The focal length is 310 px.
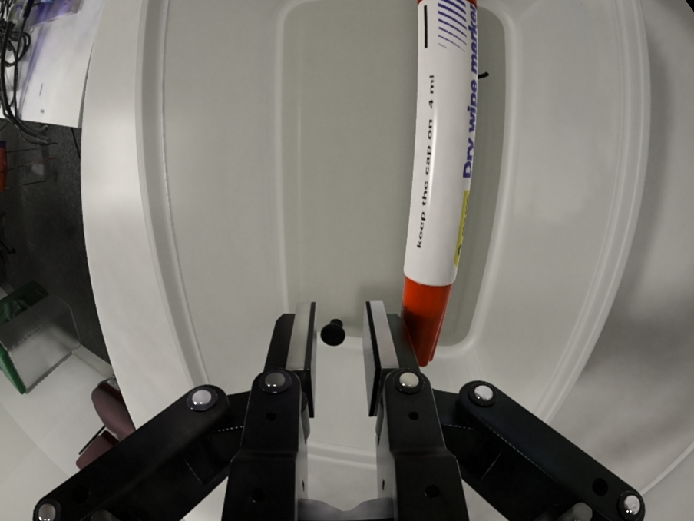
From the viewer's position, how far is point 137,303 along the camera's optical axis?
0.496 feet

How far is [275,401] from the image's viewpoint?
62 mm

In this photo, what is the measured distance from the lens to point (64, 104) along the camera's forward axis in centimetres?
25.5

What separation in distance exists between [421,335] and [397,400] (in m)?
0.04

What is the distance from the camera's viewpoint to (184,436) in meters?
0.05

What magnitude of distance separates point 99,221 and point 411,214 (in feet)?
0.55

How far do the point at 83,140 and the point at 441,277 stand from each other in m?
0.19

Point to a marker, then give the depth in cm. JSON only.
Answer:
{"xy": [448, 150], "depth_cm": 7.9}

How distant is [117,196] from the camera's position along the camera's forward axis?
4.98 inches

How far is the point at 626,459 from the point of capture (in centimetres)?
14.0

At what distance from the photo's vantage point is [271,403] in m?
0.06

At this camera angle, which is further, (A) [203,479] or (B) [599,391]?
(B) [599,391]

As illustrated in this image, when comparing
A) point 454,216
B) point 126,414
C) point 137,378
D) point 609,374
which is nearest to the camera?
point 454,216

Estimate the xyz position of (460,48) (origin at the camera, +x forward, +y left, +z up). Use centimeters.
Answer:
(6.8, -3.2, 5.9)

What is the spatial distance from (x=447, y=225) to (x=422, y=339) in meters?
0.04

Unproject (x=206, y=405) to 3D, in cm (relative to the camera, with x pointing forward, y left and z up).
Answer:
(5.8, 3.1, -3.3)

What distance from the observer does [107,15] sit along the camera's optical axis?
0.09 meters

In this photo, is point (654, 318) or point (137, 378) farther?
point (137, 378)
